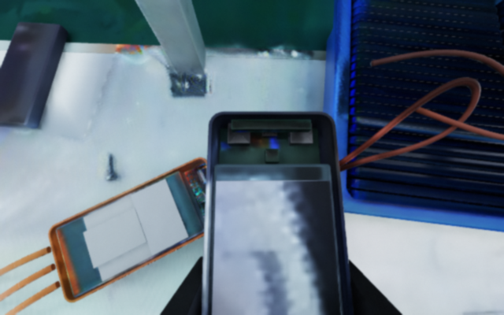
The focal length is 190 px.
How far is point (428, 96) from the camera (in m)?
0.096
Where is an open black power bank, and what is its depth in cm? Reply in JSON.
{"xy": [264, 253], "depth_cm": 9.0}
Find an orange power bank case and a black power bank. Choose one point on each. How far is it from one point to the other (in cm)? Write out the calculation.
Orange power bank case: at (65, 231), depth: about 16.8 cm
Black power bank: at (36, 51), depth: about 24.1 cm
Offset across the image: about 22.6 cm
Depth offset = 24.1 - 16.8 = 7.3 cm
Straight-line distance = sqrt(offset across the image^2 + depth offset^2) = sqrt(22.6^2 + 7.3^2) = 23.7 cm
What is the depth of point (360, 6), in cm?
19.3
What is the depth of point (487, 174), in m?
0.155
